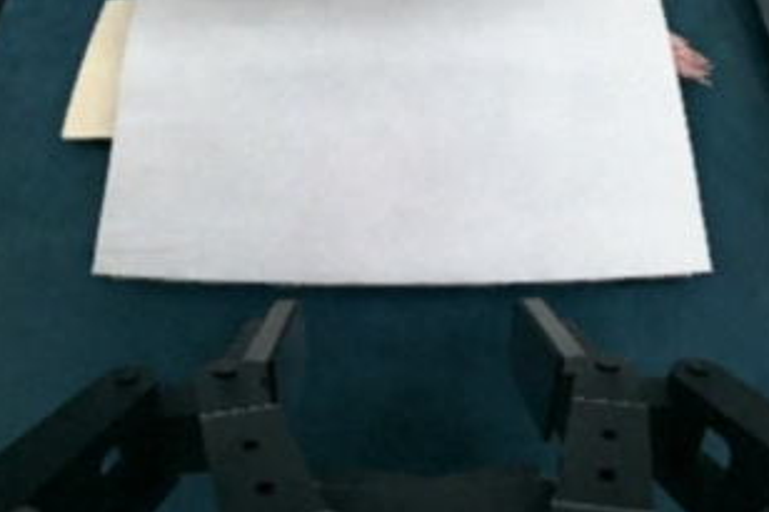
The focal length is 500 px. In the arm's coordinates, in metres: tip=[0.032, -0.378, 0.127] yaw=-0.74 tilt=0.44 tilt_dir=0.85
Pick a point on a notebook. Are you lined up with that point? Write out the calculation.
Notebook: pixel (480, 91)
Where the gripper would land: (405, 337)
Offset right in the picture: about 0.026 m
Offset up in the picture: about 0.080 m
Picture right, in the arm's axes = (cos(yaw), sin(yaw)) = (cos(-0.74), sin(-0.74)) = (0.738, -0.674)
Picture up, in the arm's axes = (-sin(yaw), cos(yaw)) = (0.674, 0.738)
Move = offset right * picture right + offset up * picture up = 0.026 * (0.738, -0.674) + 0.080 * (0.674, 0.738) = (0.073, 0.042) m
New position = tip + move = (0.032, -0.378) + (0.073, 0.042) = (0.105, -0.336) m
Distance to move = sqrt(0.073^2 + 0.042^2) = 0.084 m
Lined up (within 0.02 m)? 0.084 >= 0.02, so no
